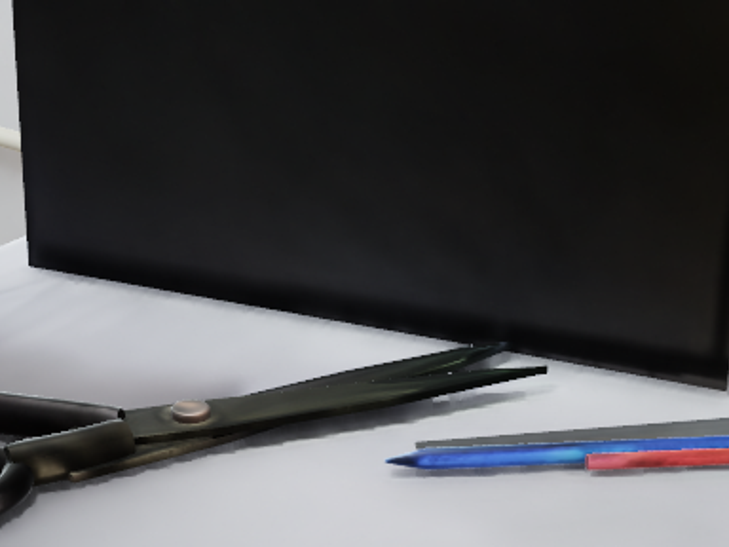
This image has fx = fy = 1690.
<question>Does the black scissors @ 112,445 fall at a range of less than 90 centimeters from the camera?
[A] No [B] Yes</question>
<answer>B</answer>
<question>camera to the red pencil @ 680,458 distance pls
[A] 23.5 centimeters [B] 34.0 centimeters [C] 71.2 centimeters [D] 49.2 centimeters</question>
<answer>D</answer>
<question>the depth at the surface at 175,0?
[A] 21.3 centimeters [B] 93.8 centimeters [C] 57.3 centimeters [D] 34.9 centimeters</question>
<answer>C</answer>
